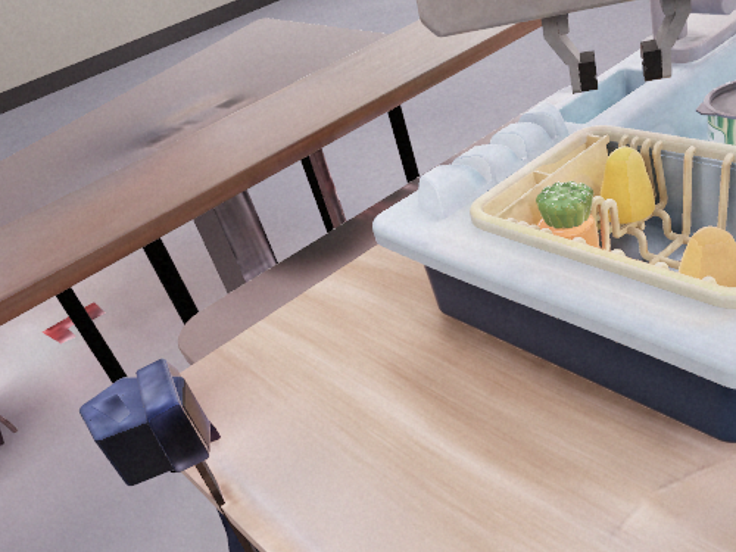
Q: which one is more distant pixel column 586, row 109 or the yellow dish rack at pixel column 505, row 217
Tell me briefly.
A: Probably pixel column 586, row 109.
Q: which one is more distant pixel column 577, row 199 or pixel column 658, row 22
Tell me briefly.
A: Probably pixel column 658, row 22.
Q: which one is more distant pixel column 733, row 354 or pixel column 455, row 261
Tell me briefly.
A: Probably pixel column 455, row 261.
